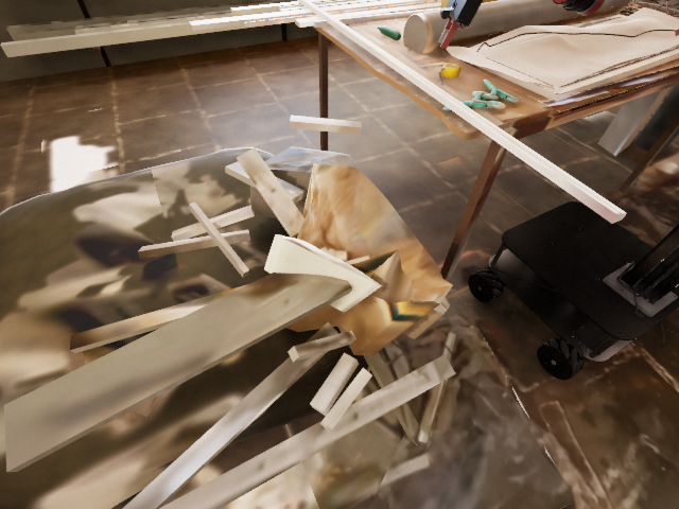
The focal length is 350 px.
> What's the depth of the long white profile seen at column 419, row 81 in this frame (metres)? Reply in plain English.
I'd estimate 1.01 m.
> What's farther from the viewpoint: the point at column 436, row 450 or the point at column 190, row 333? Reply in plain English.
Probably the point at column 436, row 450.
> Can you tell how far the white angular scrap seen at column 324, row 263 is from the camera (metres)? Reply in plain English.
Around 0.90 m.
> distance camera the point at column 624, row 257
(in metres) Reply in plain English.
1.43 m.
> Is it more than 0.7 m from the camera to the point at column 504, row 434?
yes
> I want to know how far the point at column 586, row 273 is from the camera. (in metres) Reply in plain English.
That's 1.37 m.
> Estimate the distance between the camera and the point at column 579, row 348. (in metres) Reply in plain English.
Roughly 1.35 m from the viewpoint.
